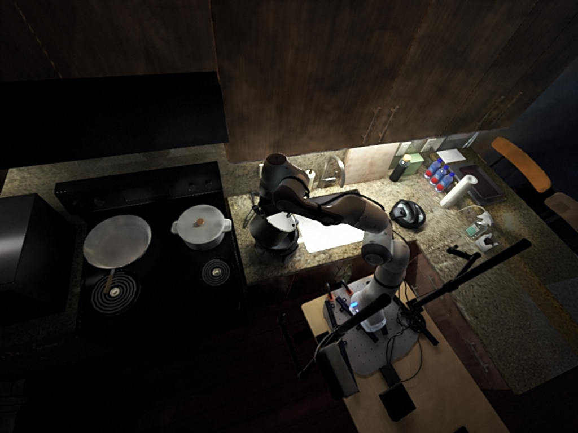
Prompt: When you look at this photo, can you tell me which of the two, the pressure cooker lid @ [410, 220] or the frying pan @ [117, 241], is positioned farther away from the camera that took it?
A) the frying pan B) the pressure cooker lid
Response: B) the pressure cooker lid

Prompt: Does the point at [29, 49] or the cookware @ [207, 225] sit farther from the camera?
A) the point at [29, 49] B) the cookware @ [207, 225]
Response: B) the cookware @ [207, 225]

Prompt: From this vantage point, how far off is the tray @ [484, 185]?
A) 3.7 feet B) 2.3 feet C) 6.0 feet D) 9.9 feet
Response: C) 6.0 feet

Prompt: Find the distance between the dark brown panel @ [439, 82] and the camera.
A) 1.6 feet B) 3.5 feet
Response: B) 3.5 feet

